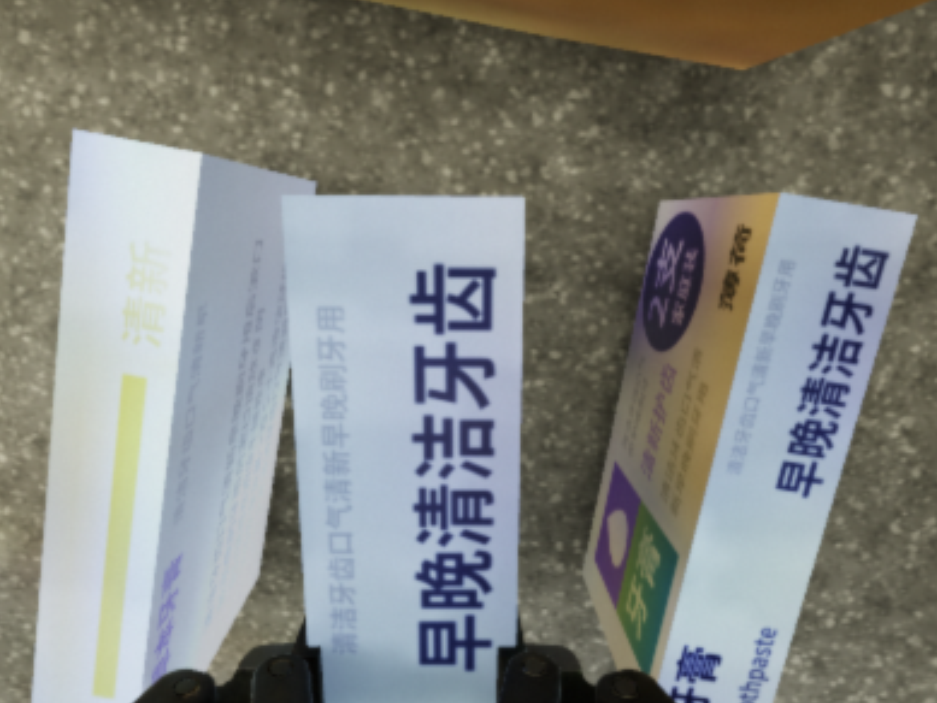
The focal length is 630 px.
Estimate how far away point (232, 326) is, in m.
0.252
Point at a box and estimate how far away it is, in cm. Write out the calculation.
Position in the image: (420, 386)
Endpoints: (299, 495), (520, 495)
Size in the image = 520 - 299 = 221 px
True size ≈ 4.9 cm
Depth = focal length × true size / size in the image = 630 × 4.9 / 221 = 14.0 cm
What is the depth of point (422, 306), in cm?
13.2
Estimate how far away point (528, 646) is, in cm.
15.3
